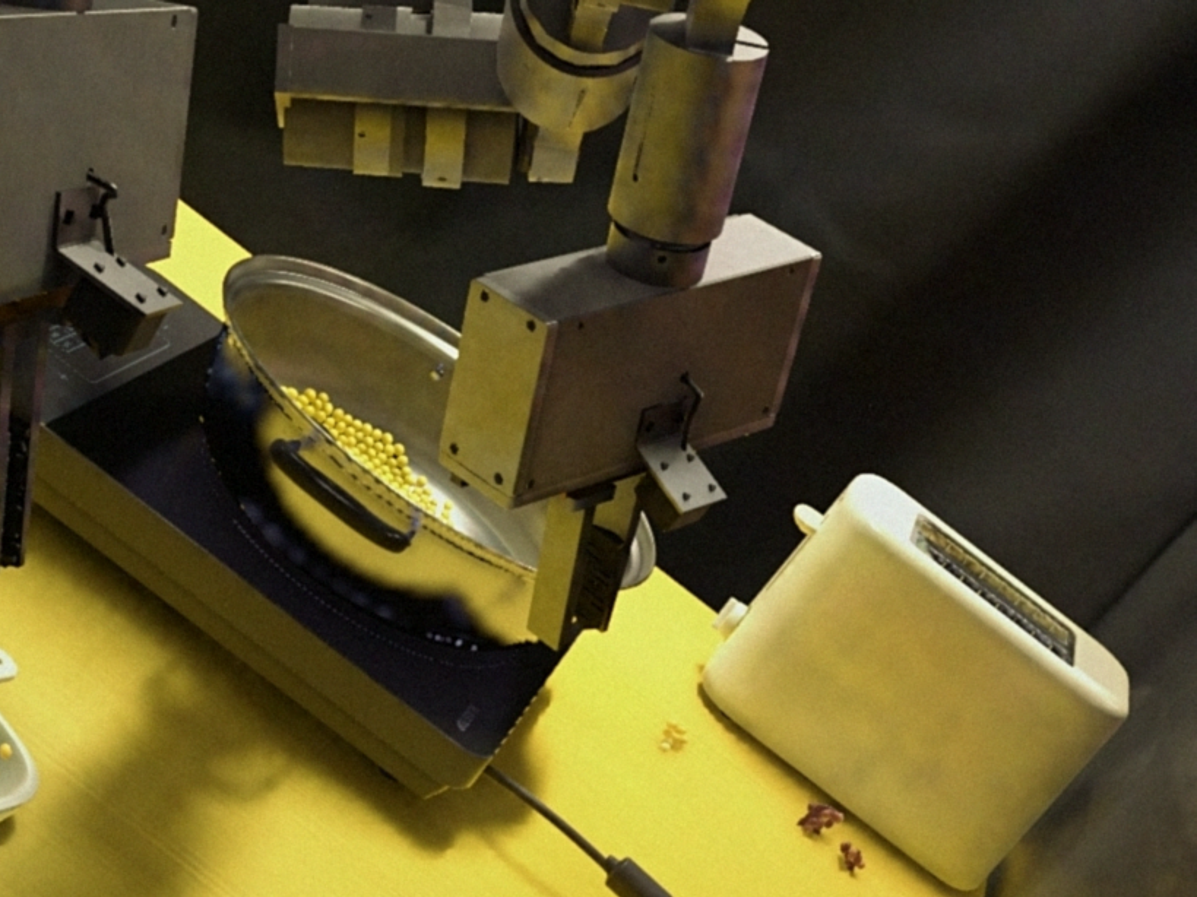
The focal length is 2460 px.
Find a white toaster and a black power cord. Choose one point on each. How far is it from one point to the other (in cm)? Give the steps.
White toaster: pixel (835, 649), depth ≈ 159.4 cm
Black power cord: pixel (627, 884), depth ≈ 128.6 cm
Offset across the image ≈ 20.7 cm
Depth offset = 159.4 - 128.6 = 30.8 cm
Straight-line distance = sqrt(offset across the image^2 + depth offset^2) = sqrt(20.7^2 + 30.8^2) = 37.1 cm
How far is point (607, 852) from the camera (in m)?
1.38
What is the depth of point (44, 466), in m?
1.25
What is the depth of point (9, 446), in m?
0.79
